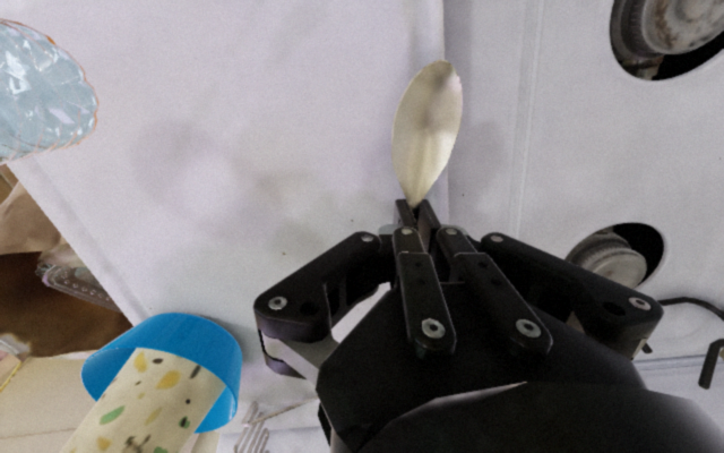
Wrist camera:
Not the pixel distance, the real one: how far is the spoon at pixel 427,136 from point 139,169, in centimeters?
Roughly 18.4 centimeters.
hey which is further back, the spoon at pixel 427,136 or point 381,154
Probably point 381,154.
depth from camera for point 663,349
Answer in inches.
Roughly 13.2 inches.
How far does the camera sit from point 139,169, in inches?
Its depth is about 7.4 inches.
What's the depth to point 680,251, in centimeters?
Somewhere near 29.5 centimeters.
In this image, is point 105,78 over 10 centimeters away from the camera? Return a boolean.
True
